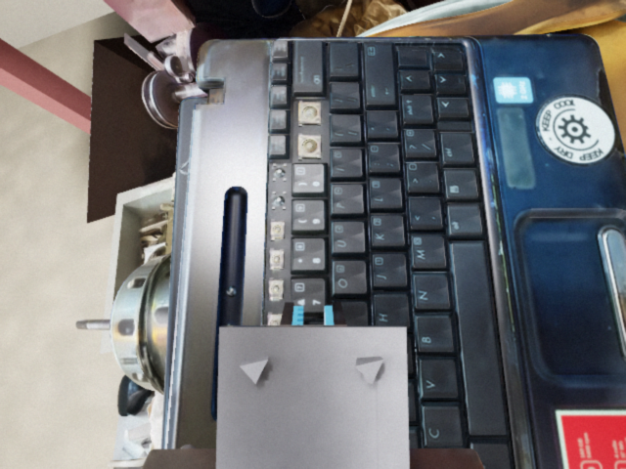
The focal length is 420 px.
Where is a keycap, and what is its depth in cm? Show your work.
Pixel: (307, 186)
Opposite edges: (291, 179), (327, 179)
Size in pixels = 327 − 291 = 36 px
Physical size ≈ 1.8 cm
Distance from the camera = focal length × physical size ÷ size in pixels = 420 × 1.8 ÷ 36 = 21.0 cm
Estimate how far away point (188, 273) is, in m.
0.197
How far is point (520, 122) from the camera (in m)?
0.218
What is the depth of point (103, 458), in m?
1.007
